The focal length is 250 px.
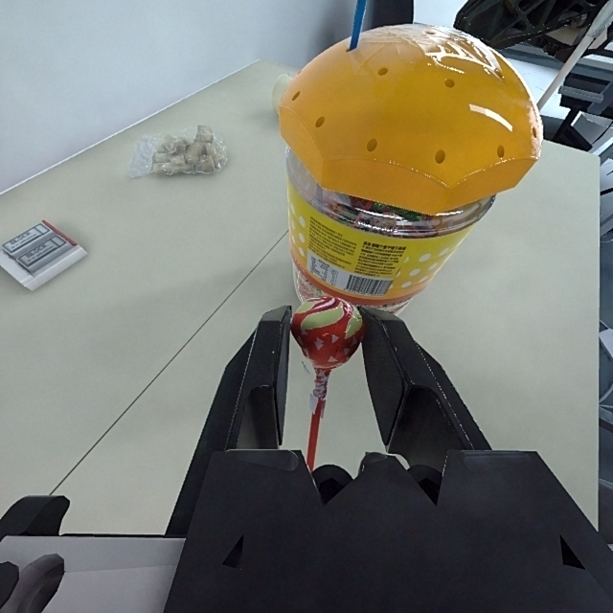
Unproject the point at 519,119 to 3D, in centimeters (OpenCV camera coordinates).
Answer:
(9.9, -8.7, 11.5)

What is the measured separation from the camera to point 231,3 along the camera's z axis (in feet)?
1.823

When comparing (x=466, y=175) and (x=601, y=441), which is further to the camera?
(x=601, y=441)

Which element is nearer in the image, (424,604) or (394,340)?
(424,604)

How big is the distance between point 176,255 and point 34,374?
18.9 cm

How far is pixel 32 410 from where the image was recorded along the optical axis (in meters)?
0.235

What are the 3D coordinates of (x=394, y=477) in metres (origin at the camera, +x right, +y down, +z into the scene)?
(0.008, 0.017, 0.024)

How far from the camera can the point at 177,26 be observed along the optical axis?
48.9cm

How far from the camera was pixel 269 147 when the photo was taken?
1.522 ft

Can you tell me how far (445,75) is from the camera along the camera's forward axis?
109 mm

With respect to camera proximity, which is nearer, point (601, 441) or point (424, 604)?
point (424, 604)

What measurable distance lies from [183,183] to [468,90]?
41.7cm

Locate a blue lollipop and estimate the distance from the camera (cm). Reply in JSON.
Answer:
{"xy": [353, 37], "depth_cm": 12.1}

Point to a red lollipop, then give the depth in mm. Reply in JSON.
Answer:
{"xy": [321, 319], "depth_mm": 82}

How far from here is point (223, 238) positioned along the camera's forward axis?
0.349 metres

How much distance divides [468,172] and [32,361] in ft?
1.321

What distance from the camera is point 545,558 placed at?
1.9cm

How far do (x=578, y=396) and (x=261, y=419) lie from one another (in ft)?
1.182

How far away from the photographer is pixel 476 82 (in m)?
0.110

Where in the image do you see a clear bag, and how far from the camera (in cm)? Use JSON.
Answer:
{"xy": [194, 141], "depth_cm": 39.7}
